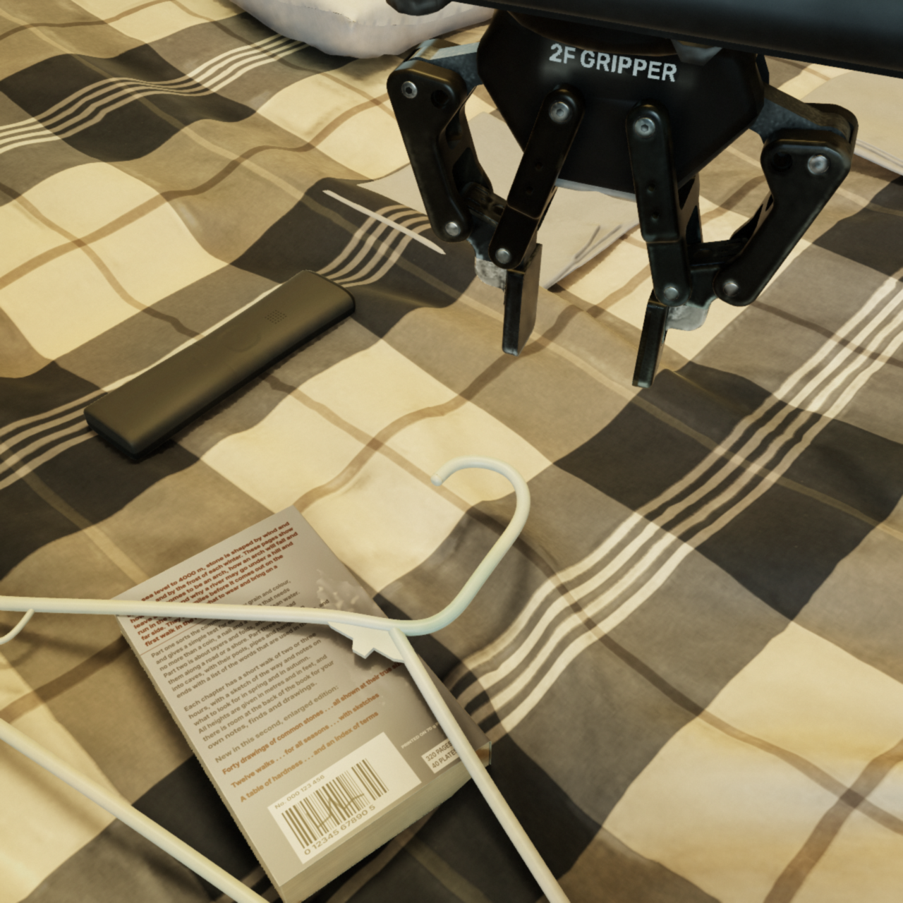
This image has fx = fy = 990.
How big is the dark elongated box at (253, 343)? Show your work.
Real size ≈ 18.8 cm
Opposite edges: (104, 438), (344, 287)
Apparent size = √((344 - 104)² + (438 - 287)²) = 284 px
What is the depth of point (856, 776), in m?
0.43
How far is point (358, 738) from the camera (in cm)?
43.4
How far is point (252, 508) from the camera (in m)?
0.56
